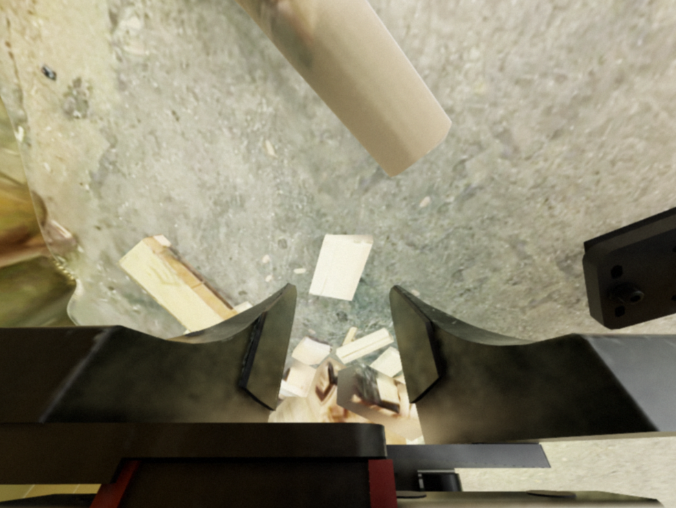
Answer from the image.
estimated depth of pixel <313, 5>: 8.7 cm
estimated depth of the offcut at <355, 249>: 15.1 cm
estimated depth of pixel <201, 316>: 17.7 cm
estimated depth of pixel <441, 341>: 7.8 cm
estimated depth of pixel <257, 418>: 9.2 cm
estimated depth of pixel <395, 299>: 13.2 cm
